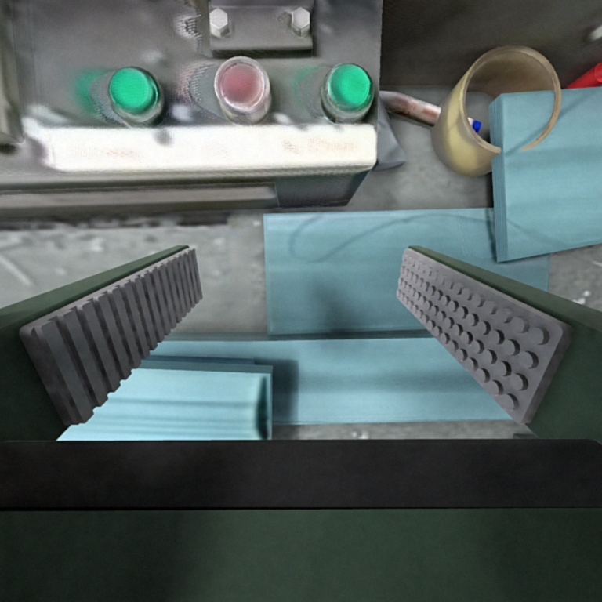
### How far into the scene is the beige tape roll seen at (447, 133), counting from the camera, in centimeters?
21.6 cm

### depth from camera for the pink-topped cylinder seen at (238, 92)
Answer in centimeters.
13.9 cm

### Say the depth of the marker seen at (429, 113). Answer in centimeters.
22.5 cm

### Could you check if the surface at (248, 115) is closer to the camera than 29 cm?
yes

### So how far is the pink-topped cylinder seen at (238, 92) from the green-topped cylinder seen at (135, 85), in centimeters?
5.6 cm

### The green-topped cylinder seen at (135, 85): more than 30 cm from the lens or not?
no

